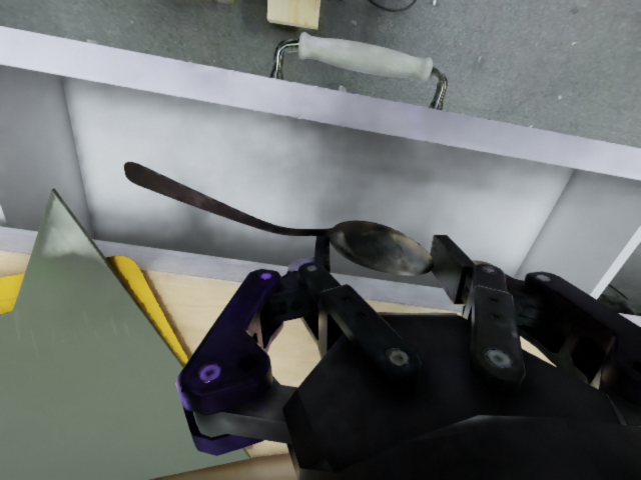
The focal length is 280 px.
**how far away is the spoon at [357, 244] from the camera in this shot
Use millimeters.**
Approximately 166 millimeters

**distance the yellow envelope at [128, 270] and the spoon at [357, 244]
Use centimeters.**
Approximately 14.7 centimeters

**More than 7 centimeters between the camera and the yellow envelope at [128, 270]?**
Yes

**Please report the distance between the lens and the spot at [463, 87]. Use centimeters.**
Approximately 92.5 centimeters

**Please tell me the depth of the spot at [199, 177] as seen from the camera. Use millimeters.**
Approximately 306 millimeters

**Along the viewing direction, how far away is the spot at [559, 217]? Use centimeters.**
Approximately 31.4 centimeters

